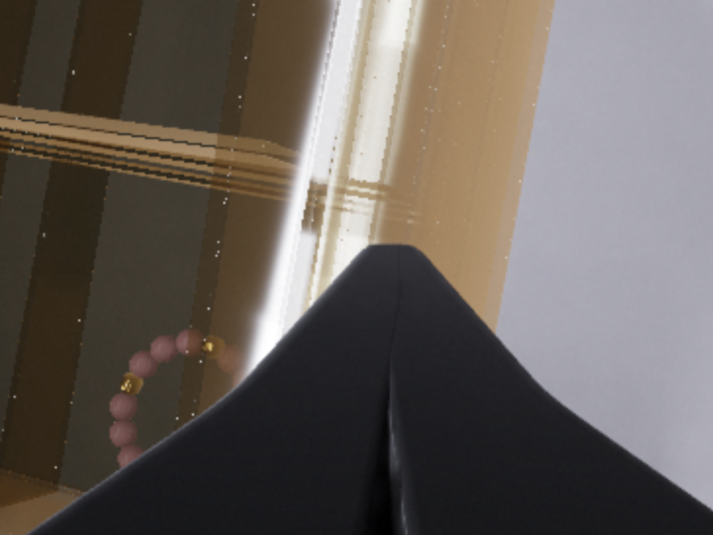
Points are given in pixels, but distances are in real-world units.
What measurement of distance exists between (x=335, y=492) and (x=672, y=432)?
0.146 meters

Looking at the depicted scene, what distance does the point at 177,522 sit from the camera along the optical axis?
0.114ft

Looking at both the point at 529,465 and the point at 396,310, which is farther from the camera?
the point at 396,310

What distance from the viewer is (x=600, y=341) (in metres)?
0.176

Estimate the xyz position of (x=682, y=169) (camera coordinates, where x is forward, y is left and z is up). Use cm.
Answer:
(17.2, -5.5, 1.7)

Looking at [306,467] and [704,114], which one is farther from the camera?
[704,114]

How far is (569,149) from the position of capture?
179mm

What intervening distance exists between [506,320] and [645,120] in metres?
0.042

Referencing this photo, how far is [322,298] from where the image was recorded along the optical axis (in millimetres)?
63

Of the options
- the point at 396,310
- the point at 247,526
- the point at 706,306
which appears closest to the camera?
the point at 247,526

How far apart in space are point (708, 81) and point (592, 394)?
0.057m

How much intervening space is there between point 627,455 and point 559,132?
0.477ft

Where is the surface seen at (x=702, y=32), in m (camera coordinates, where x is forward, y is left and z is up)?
(0.172, -0.059, 0.040)

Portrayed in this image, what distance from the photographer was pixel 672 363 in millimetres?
172

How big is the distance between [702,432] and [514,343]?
3.5cm

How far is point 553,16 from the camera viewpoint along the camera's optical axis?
0.593 feet

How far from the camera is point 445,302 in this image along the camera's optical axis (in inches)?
2.42

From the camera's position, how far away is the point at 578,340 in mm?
177

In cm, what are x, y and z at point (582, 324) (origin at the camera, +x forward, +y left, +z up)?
(17.7, -3.9, -1.0)

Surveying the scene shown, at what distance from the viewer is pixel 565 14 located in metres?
0.180

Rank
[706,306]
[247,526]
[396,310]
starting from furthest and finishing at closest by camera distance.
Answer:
1. [706,306]
2. [396,310]
3. [247,526]

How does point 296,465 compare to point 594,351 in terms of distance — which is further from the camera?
point 594,351
